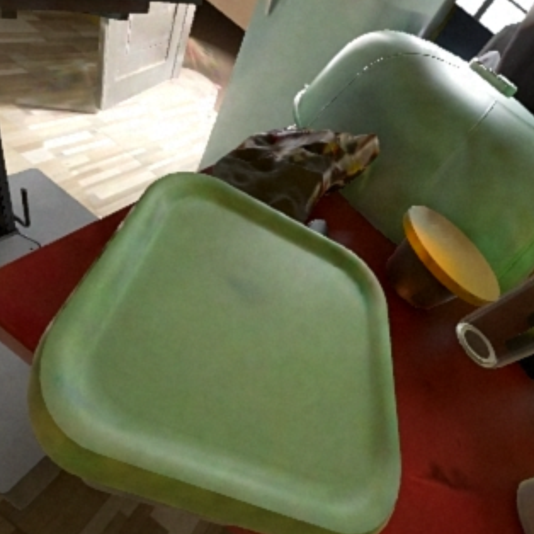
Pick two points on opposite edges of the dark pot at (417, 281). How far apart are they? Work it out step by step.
True size ~ 7.7 cm
Edge pixels: (392, 255), (436, 306)
Size in the image = sqrt((436 - 392)**2 + (306 - 255)**2) = 67 px
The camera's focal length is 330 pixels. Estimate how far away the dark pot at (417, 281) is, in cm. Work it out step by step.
Depth = focal length * true size / size in the image = 330 * 7.7 / 67 = 37.9 cm
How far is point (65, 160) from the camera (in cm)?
138.4
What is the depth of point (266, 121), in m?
1.344
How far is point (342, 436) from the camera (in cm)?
12.6
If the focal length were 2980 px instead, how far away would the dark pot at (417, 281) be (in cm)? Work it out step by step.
Depth = focal length * true size / size in the image = 2980 * 7.7 / 67 = 342.5 cm
